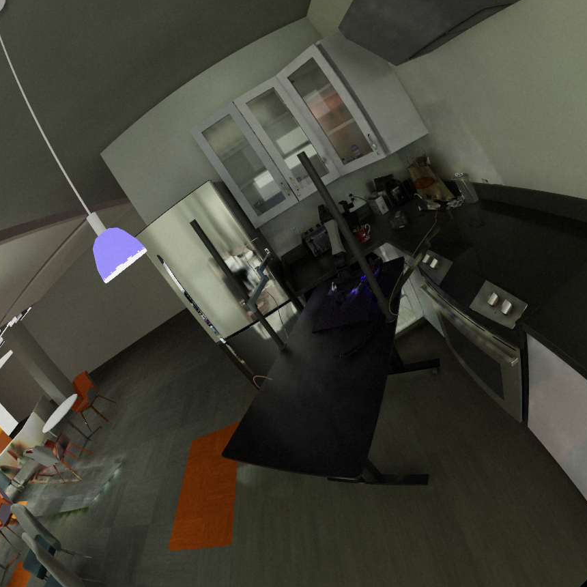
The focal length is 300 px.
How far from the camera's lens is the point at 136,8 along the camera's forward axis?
76.4cm

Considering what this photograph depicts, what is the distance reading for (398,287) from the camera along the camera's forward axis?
3.980ft

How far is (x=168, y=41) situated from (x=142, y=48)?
18.8 centimetres

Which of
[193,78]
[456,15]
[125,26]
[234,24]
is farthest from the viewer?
[193,78]

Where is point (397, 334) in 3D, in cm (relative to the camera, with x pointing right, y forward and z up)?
(85.6, 233.9, -34.4)

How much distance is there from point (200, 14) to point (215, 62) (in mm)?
789

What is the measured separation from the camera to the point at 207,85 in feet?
6.325

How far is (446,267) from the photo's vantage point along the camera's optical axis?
4.079ft

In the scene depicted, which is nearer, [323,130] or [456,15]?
[456,15]

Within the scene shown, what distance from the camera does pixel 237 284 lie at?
1331mm

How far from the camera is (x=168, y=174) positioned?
85.92 inches

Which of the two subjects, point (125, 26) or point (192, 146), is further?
point (192, 146)

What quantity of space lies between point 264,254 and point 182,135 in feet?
4.143

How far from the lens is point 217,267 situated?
175.1 centimetres

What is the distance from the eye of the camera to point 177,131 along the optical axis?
6.729ft

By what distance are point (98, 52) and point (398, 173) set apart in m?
2.381

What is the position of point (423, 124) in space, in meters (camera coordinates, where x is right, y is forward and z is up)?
(0.872, 1.612, 1.093)
